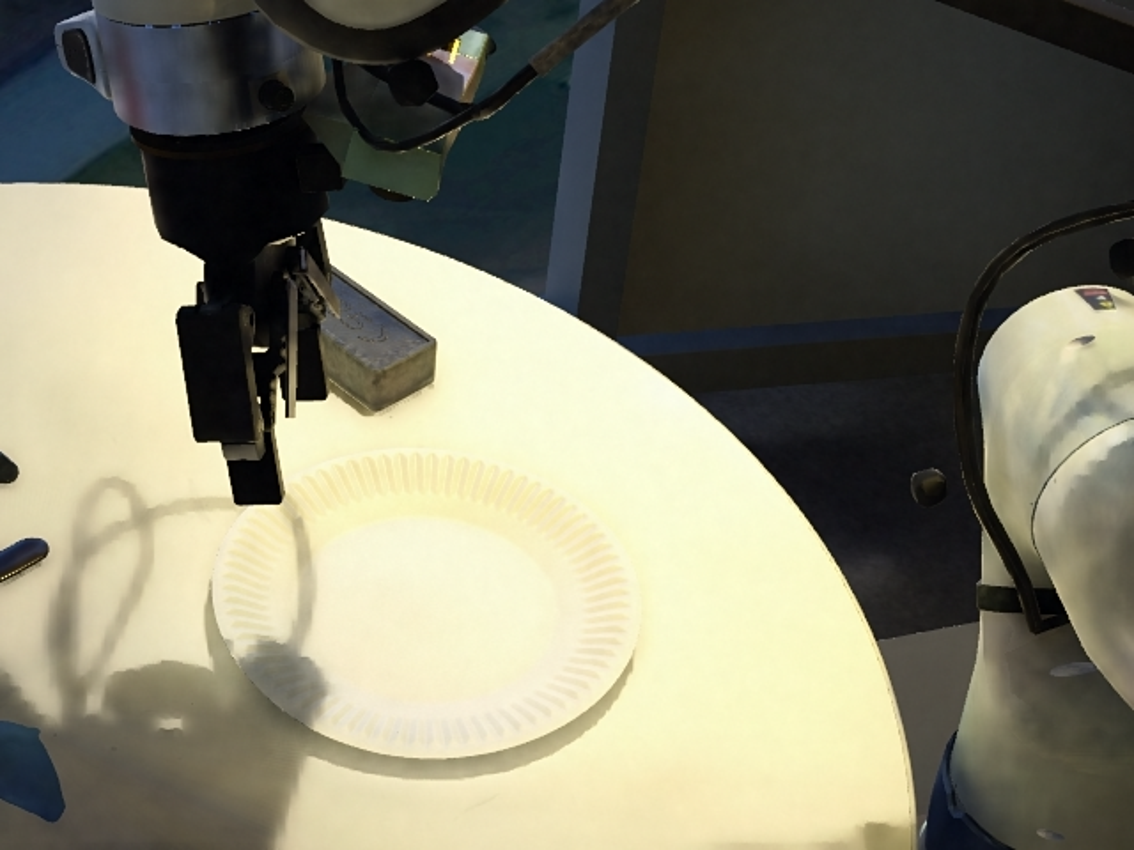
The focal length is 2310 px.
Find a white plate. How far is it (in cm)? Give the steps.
Location: (390, 560)
Edge pixels: (212, 603), (640, 603)
Apparent size = 640 - 212 = 428 px
Physical size: about 22.3 cm
Distance from the camera = focal length * physical size / apparent size = 2310 * 22.3 / 428 = 120.4 cm
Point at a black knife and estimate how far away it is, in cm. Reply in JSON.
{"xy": [25, 560], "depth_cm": 121.7}
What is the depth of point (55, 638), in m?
1.18
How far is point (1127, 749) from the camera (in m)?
1.11
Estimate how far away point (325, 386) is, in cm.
107.4
